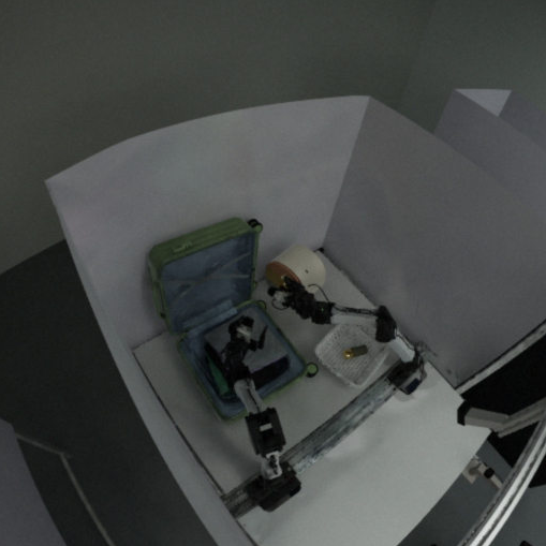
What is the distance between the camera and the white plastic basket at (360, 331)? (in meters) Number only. 1.60
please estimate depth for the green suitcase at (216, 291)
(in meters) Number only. 1.51
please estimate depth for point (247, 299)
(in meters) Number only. 1.53
